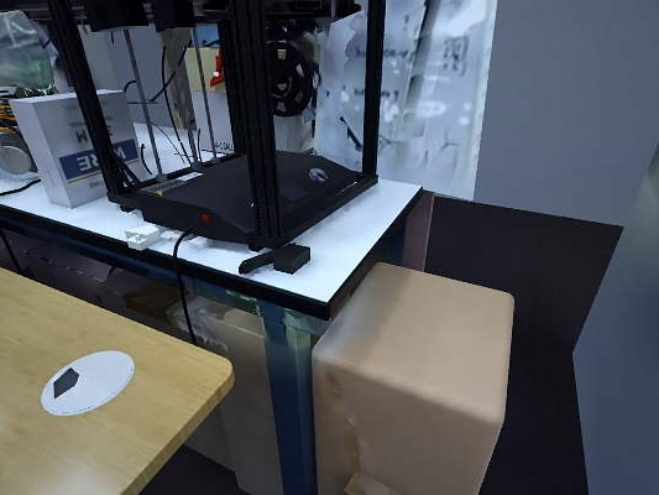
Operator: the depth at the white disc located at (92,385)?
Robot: About 43.3 cm.
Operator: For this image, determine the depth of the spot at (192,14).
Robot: About 77.0 cm.
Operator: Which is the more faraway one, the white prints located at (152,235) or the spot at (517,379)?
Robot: The spot at (517,379).
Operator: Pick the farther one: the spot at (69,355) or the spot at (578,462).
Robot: The spot at (578,462).
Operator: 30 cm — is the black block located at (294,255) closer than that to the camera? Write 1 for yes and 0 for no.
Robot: 0
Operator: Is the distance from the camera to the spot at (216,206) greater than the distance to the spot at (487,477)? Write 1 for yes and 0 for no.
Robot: 0
